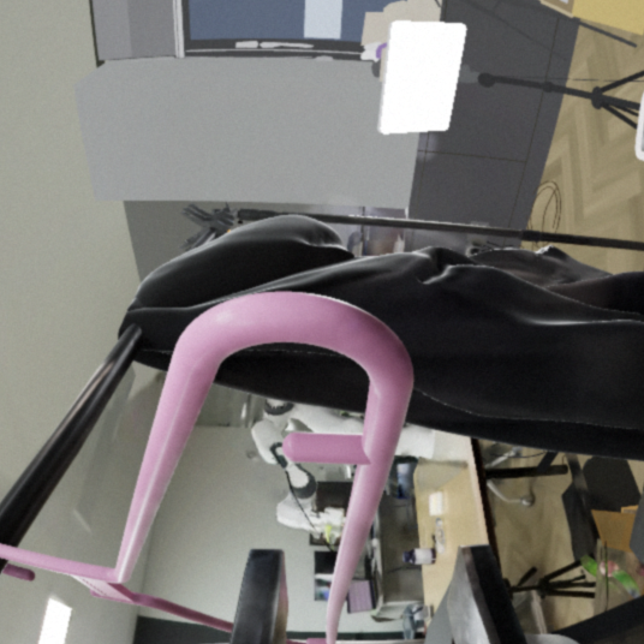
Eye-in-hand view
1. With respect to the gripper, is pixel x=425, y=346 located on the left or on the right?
Right
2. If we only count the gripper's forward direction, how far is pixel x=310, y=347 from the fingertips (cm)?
Around 34.8 cm
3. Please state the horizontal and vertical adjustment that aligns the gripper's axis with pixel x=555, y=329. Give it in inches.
Right by 7.8 in; down by 2.2 in
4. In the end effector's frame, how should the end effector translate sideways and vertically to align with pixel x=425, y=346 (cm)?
Right by 7.8 cm; down by 7.4 cm
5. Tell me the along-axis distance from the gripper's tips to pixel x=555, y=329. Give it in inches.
Around 12.8 in
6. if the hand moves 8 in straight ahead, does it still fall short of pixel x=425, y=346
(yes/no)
Yes
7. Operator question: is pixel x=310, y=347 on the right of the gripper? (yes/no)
No
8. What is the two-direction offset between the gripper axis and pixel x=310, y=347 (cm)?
Left by 2.5 cm; down by 7.9 cm
